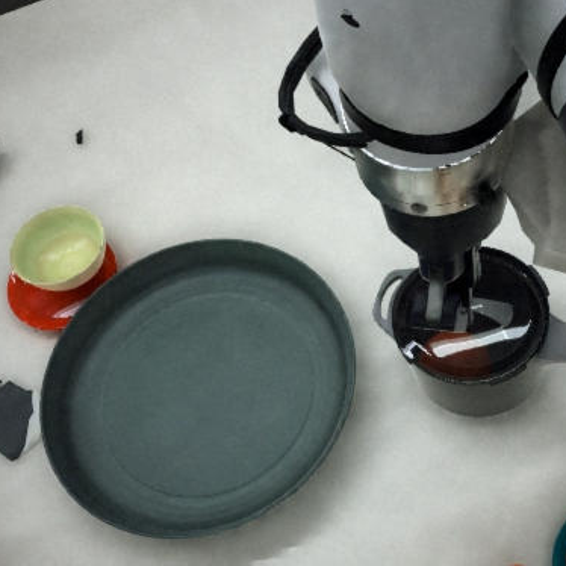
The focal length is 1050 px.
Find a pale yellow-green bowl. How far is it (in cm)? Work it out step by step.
Position in the image: (76, 256)
Edges: (9, 248), (105, 248)
Apparent size = 105 − 9 = 96 px
True size ≈ 8.5 cm
Distance from the camera = focal length × true size ÷ apparent size = 1050 × 8.5 ÷ 96 = 93.0 cm
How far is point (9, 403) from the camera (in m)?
0.858
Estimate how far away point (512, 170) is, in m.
0.563
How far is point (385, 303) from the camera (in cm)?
86.9
